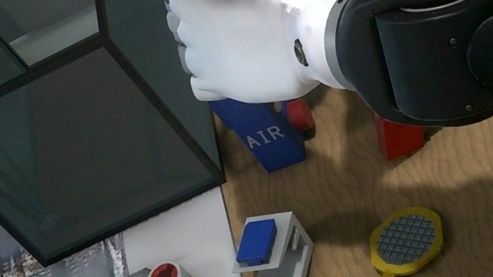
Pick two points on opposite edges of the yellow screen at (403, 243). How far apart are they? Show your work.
Actual span ≈ 5.0 cm
Opposite edges: (375, 267), (438, 215)
Apparent span = √((438 - 375)² + (267 - 215)²) = 82 px
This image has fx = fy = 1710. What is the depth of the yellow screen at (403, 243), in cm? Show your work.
Depth = focal length · actual span / apparent span = 1710 · 5.0 / 82 = 104.3 cm
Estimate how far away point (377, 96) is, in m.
0.88
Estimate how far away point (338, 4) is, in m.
0.89
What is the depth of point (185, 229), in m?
1.13
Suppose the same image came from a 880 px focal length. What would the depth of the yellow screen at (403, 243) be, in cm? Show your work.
Depth = focal length · actual span / apparent span = 880 · 5.0 / 82 = 53.7 cm
